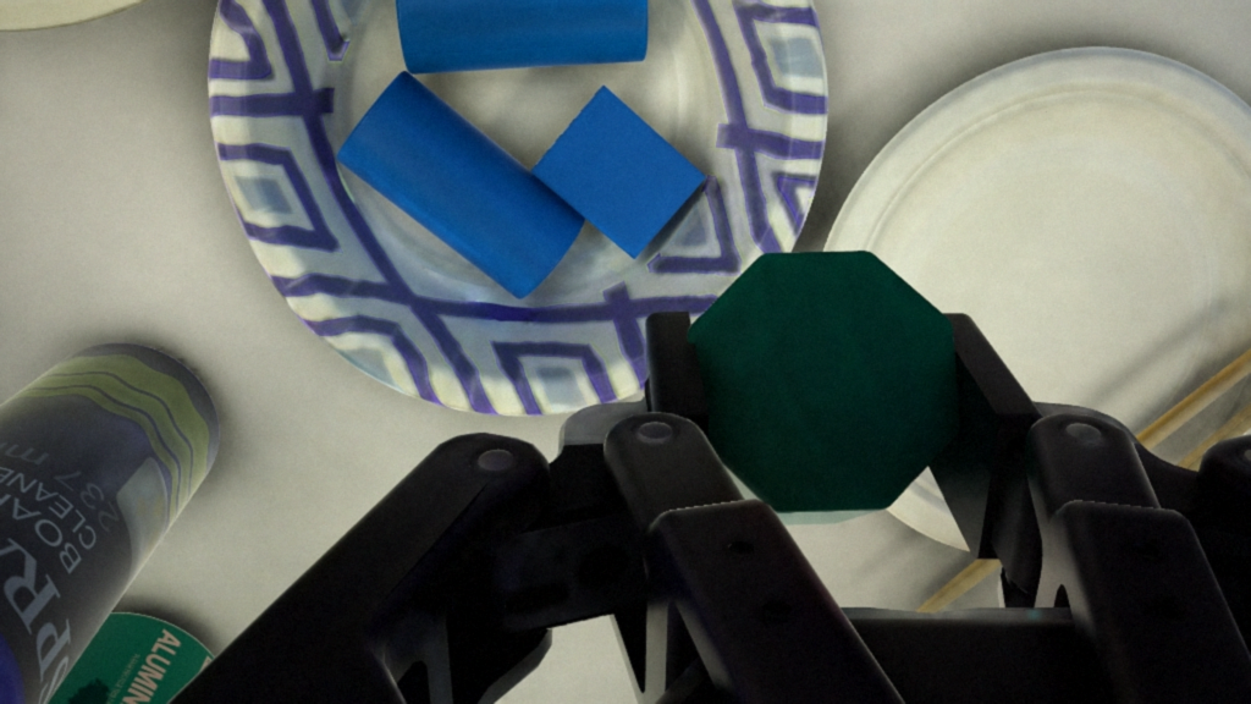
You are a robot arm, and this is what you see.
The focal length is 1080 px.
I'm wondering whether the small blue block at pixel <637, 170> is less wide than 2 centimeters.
no
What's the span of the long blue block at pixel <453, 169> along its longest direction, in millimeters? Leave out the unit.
60
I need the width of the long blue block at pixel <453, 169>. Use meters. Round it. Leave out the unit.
0.03
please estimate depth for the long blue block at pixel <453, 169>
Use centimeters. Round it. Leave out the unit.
27
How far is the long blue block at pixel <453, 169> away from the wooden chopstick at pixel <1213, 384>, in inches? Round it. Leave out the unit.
9
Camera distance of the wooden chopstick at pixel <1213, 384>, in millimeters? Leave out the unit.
316
